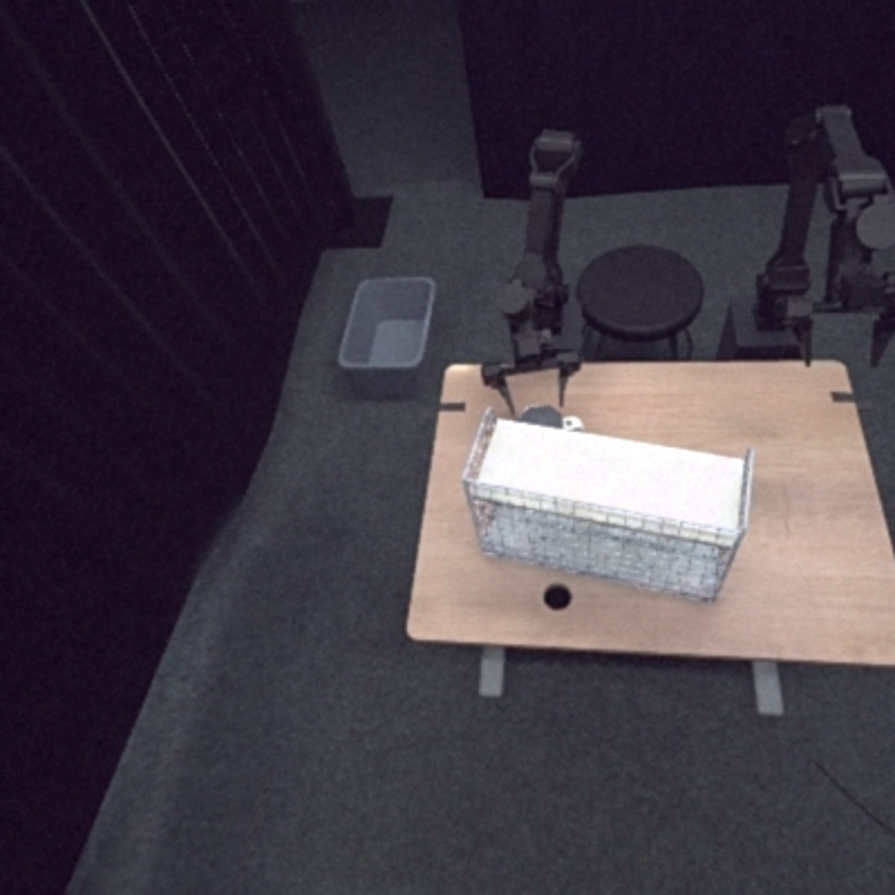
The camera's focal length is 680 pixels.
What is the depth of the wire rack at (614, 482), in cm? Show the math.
Physical size ≈ 41.3 cm
Edge pixels: (463, 484), (747, 528)
Size in pixels = √((747 − 463)² + (528 − 484)²) = 287 px
Distance from the camera = focal length × physical size / size in pixels = 680 × 41.3 / 287 = 97.9 cm
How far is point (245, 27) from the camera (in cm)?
206.7
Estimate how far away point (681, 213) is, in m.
2.629
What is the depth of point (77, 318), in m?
1.405
